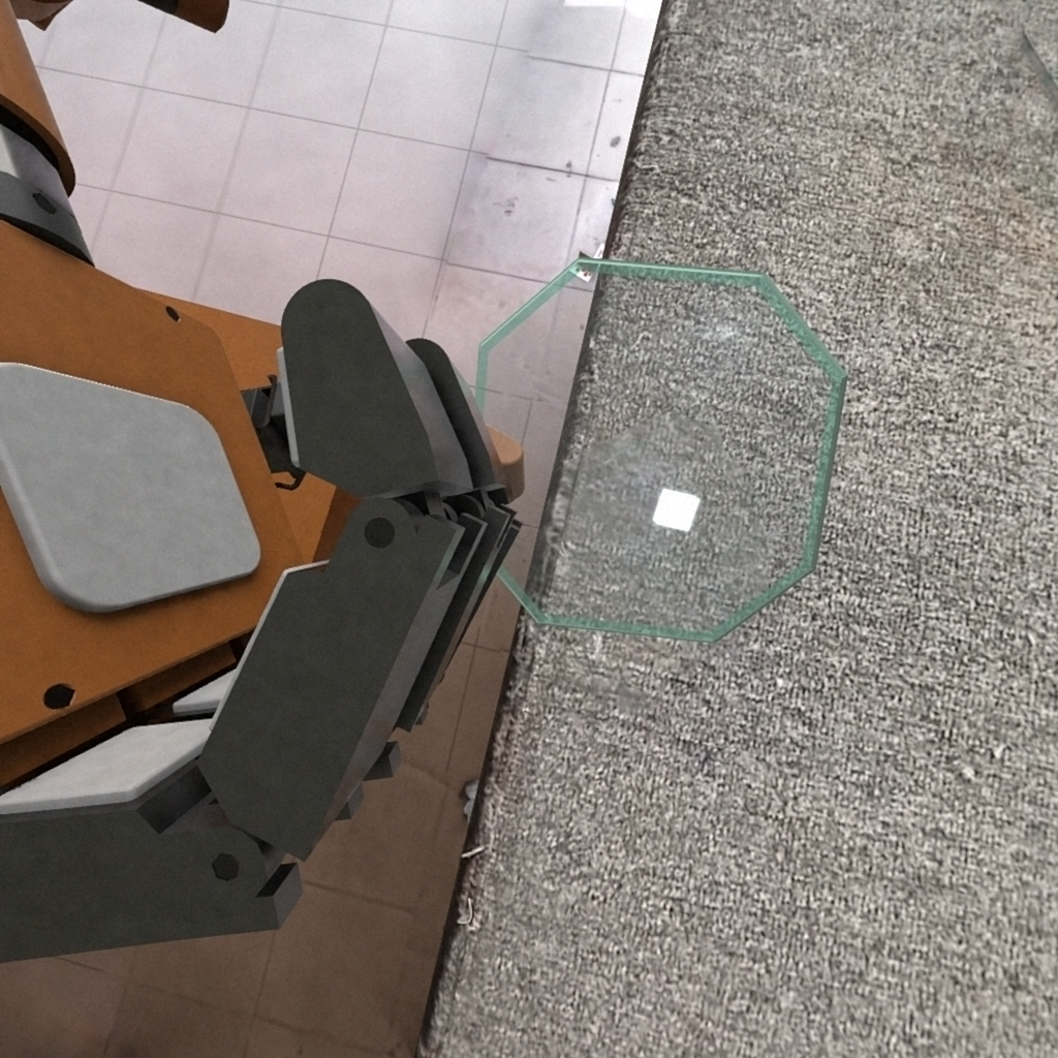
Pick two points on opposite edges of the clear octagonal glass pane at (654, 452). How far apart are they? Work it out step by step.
Physical size ≈ 14.5 cm
Edges: (639, 635), (671, 264)
Size in the image = √((671 - 639)² + (635 - 264)²) = 372 px
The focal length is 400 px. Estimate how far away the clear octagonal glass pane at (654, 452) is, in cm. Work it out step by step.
Distance = focal length · physical size / size in the image = 400 · 14.5 / 372 = 15.6 cm
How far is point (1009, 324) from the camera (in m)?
0.198
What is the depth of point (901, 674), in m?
0.187
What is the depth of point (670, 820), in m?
0.186
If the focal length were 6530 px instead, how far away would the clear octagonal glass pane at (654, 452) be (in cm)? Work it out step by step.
Distance = focal length · physical size / size in the image = 6530 · 14.5 / 372 = 254.5 cm
